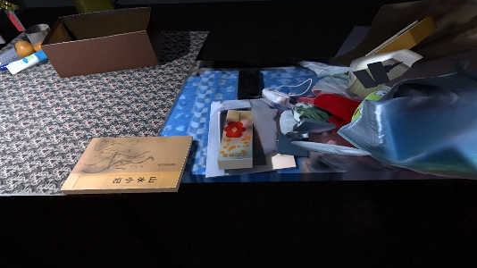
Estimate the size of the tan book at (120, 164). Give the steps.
Physical size ≈ 25.3 cm
Edge pixels: (75, 166), (185, 163)
Size in the image = √((185 - 75)² + (166 - 163)²) = 110 px
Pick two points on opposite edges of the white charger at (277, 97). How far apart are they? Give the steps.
Physical size ≈ 8.1 cm
Edge pixels: (262, 92), (289, 101)
Size in the image = √((289 - 262)² + (101 - 92)²) = 28 px
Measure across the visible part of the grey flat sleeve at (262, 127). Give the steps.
Physical size ≈ 5.7 cm
Edge pixels: (254, 129), (276, 126)
Size in the image = √((276 - 254)² + (129 - 126)²) = 22 px
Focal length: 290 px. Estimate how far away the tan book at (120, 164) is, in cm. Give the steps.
Depth = focal length × physical size / size in the image = 290 × 25.3 / 110 = 66.7 cm
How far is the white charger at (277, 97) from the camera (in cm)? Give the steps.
Depth = focal length × physical size / size in the image = 290 × 8.1 / 28 = 83.9 cm
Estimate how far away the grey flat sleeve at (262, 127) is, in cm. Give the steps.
Depth = focal length × physical size / size in the image = 290 × 5.7 / 22 = 75.1 cm
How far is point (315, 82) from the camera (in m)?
0.872
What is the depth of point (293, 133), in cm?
68.0
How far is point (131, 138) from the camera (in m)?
0.738
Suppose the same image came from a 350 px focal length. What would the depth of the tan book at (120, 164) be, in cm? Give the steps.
Depth = focal length × physical size / size in the image = 350 × 25.3 / 110 = 80.5 cm
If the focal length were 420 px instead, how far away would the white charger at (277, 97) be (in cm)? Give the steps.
Depth = focal length × physical size / size in the image = 420 × 8.1 / 28 = 121.5 cm
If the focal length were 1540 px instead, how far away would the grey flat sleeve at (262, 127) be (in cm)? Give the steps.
Depth = focal length × physical size / size in the image = 1540 × 5.7 / 22 = 399.0 cm
